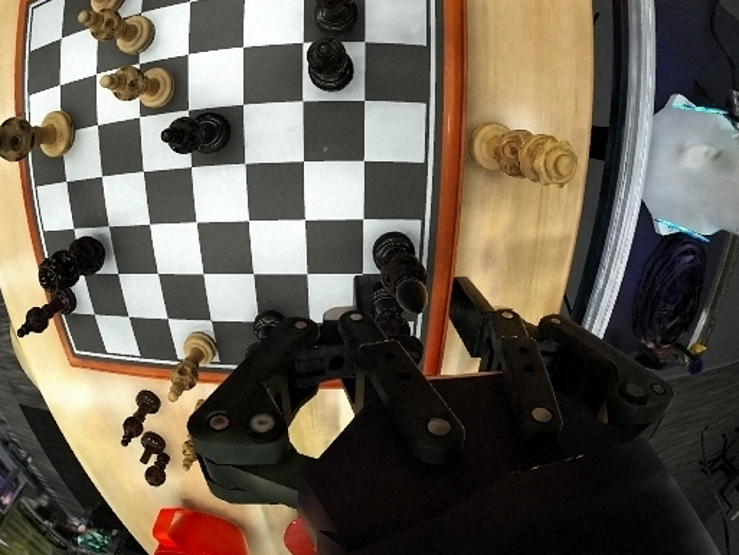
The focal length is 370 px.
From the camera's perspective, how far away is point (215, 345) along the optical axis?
0.27m

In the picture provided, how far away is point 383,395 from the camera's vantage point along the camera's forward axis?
8.5 centimetres

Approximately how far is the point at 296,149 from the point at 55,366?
373mm

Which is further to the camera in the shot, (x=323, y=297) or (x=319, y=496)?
(x=323, y=297)

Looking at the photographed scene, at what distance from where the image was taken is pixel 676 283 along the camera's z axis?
16.57 inches

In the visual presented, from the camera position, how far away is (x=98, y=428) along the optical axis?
34.1cm

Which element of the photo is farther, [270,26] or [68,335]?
[68,335]

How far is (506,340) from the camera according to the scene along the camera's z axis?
10.3 cm

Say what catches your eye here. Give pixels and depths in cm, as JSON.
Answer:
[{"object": "light pawn", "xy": [147, 90], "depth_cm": 17.5}, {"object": "dark pawn", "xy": [330, 2], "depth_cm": 15.0}]

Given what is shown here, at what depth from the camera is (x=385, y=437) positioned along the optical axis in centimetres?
7.7

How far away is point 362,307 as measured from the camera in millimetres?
134

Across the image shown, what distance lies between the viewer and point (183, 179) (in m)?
0.22

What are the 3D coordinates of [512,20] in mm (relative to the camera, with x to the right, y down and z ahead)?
(108, -188, 211)

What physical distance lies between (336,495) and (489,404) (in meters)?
0.05

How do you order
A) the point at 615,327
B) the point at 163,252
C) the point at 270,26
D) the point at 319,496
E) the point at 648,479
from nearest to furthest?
1. the point at 648,479
2. the point at 319,496
3. the point at 270,26
4. the point at 163,252
5. the point at 615,327

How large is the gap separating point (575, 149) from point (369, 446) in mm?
281

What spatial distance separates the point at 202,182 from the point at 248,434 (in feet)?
0.67

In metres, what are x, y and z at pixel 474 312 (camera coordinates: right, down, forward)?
(0.042, 0.014, 0.141)
